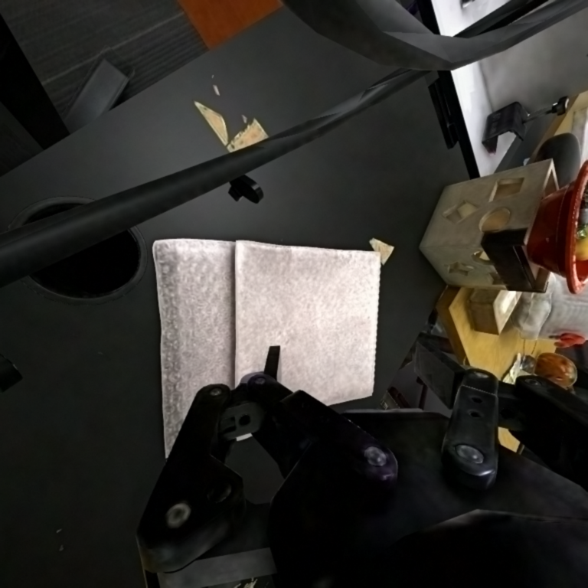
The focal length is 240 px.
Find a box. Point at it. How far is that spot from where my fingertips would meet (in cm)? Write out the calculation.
Where the fingertips would meet: pixel (344, 349), depth: about 16.6 cm
Box: pixel (488, 213), depth: about 36.2 cm
Ahead = object depth - fingertip depth = 36.2 - 16.6 = 19.6 cm
Right of the fingertips: about 26.1 cm
Down from the fingertips: about -16.1 cm
Straight-line distance = sqrt(ahead^2 + right^2 + down^2) = sqrt(19.6^2 + 26.1^2 + (-16.1)^2) = 36.4 cm
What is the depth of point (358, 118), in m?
0.32
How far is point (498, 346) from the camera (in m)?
0.61
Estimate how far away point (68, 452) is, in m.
0.19
